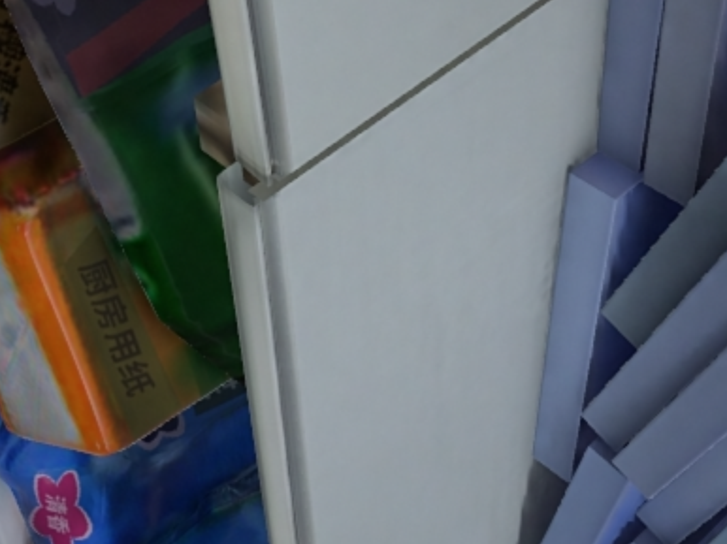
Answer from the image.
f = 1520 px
Please give distance of pixel [166, 467] from pixel [594, 290]. Answer in inches. Leave out the unit. 22.0
Which one is farther, camera-wise: pixel [592, 531] or pixel [32, 44]? pixel [32, 44]
How far does the camera sit from pixel [166, 467] (inches)? Leave out the unit. 39.6
I'd like to know how much farther pixel [179, 119] is than pixel [594, 290] from where the camera is. Answer in inches. Leave out the unit. 9.5
